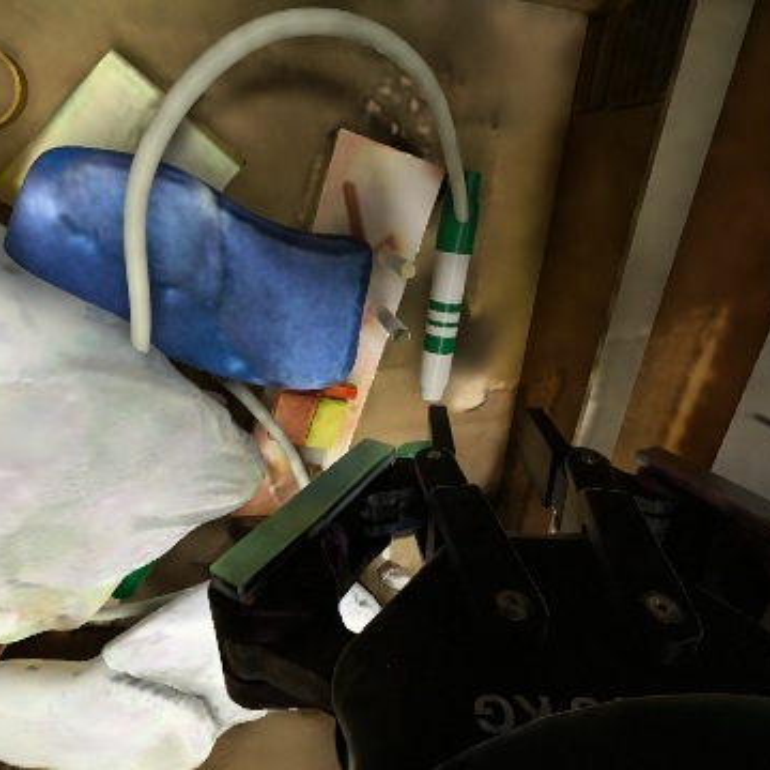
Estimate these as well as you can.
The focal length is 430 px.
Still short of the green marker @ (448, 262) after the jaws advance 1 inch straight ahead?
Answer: Yes
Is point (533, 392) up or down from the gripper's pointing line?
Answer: To aim directly at point (533, 392), the end effector must shift, in its own frame, down.
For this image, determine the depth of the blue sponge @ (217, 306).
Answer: Roughly 6.4 inches from the viewpoint.
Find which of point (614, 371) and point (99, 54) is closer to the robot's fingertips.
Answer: closer: point (614, 371)
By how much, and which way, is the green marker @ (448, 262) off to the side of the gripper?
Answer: Just about 0.4 inches left.
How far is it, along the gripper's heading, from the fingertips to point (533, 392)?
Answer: Around 3.4 inches forward.
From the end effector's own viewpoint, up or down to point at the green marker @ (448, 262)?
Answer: Head up to aim at the green marker @ (448, 262).
